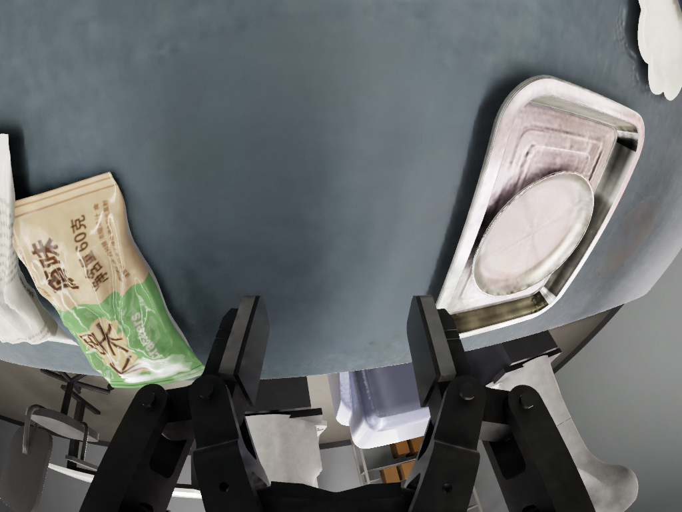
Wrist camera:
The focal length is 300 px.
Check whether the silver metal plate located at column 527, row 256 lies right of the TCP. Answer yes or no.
yes
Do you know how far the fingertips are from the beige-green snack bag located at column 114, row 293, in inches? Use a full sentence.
The straight-line distance between the gripper tips and the beige-green snack bag located at column 114, row 293 is 5.7 inches.
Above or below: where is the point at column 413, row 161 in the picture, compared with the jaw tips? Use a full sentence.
The point at column 413, row 161 appears above the jaw tips in the picture.
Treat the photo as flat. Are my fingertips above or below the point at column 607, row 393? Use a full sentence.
In the photo, the fingertips are above the point at column 607, row 393.
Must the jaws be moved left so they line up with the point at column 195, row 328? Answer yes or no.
yes
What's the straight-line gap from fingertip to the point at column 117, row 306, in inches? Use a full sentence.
The Euclidean distance from the gripper fingertips to the point at column 117, row 306 is 5.7 inches.
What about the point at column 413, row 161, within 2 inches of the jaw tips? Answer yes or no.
no
